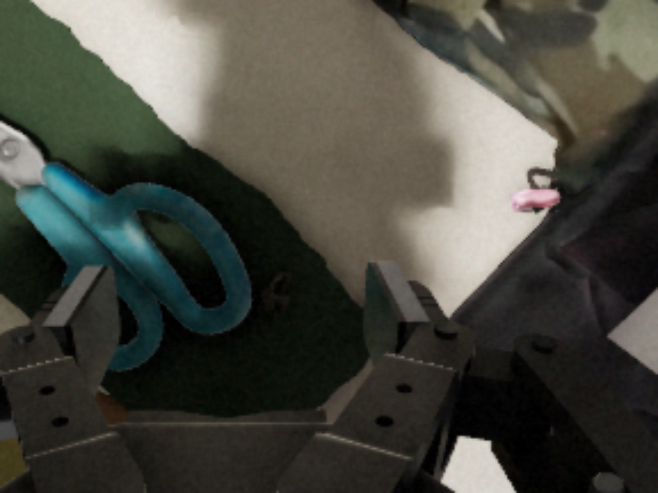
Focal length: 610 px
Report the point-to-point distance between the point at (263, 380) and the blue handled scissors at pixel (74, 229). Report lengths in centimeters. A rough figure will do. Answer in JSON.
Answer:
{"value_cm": 11}
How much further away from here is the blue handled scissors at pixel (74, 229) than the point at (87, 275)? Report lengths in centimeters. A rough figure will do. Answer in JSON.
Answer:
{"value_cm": 9}
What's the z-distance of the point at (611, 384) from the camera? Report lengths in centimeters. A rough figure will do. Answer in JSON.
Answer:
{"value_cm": 23}
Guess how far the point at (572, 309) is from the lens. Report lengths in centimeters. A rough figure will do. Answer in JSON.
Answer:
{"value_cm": 26}
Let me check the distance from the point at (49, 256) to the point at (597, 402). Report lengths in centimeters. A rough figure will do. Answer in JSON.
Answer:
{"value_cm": 22}
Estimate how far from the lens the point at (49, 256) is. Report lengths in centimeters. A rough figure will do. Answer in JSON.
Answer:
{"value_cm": 24}
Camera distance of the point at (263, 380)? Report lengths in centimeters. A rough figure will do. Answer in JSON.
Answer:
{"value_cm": 27}
